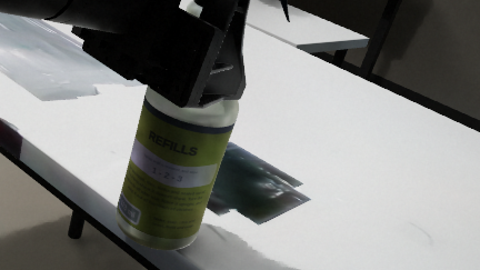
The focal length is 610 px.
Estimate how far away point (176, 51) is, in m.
0.357
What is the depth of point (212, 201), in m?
0.568
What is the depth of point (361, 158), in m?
0.785
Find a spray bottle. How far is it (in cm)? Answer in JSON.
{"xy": [189, 161], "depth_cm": 43.4}
